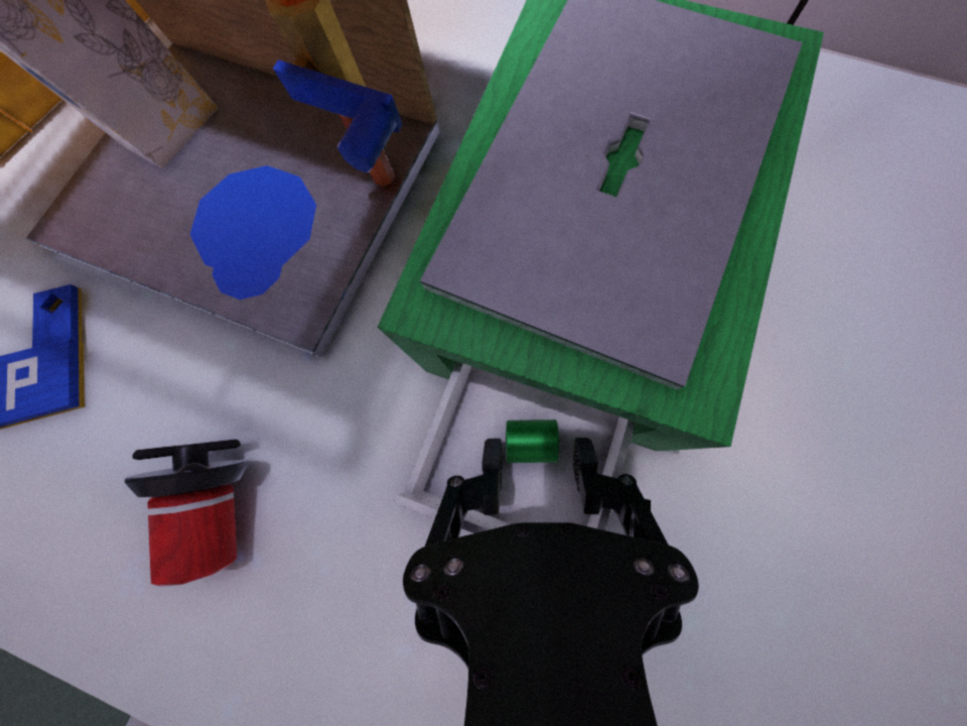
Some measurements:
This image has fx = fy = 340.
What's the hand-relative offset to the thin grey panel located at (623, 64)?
0.04 metres to the right / 0.16 metres up / 0.08 metres forward
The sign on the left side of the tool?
yes
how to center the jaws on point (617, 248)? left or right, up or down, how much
0.03 metres to the right / 0.09 metres up
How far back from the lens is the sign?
0.22 metres
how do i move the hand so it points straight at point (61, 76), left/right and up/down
0.25 metres to the left / 0.17 metres up
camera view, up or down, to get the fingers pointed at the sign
up
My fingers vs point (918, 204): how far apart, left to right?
0.26 metres to the right
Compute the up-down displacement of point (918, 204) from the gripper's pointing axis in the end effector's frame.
0.11 metres up
